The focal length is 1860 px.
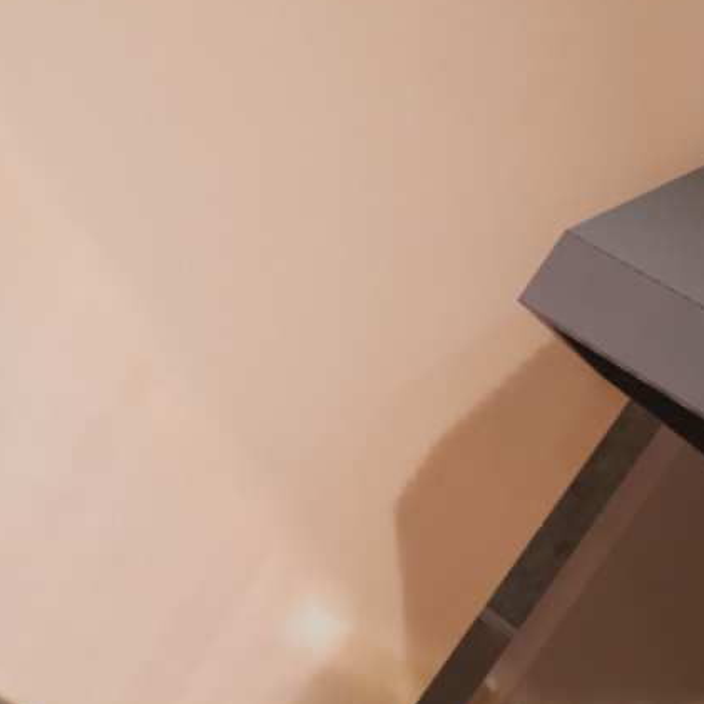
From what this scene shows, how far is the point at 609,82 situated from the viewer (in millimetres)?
749

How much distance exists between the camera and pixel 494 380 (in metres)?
0.761

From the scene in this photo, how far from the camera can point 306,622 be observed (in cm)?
76.2

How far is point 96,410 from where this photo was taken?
72.6 cm

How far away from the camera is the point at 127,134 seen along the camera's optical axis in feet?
2.329

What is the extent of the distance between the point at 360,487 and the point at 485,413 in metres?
0.060

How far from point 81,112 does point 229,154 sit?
0.058 meters

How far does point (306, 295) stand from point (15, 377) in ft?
0.384

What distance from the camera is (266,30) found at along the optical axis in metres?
0.715

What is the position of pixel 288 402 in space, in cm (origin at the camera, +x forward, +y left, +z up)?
(74.3, 2.5, -2.0)

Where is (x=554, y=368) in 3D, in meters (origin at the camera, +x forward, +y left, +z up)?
(0.766, -0.083, -0.007)

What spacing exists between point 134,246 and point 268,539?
0.130 meters

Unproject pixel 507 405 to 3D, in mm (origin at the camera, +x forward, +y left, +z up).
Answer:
(764, -64, -22)

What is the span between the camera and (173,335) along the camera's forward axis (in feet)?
2.387

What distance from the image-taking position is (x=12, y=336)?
0.714 metres

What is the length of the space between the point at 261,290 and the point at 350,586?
0.129 metres

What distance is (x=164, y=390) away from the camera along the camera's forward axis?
731 millimetres

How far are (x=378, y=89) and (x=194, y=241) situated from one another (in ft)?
0.301
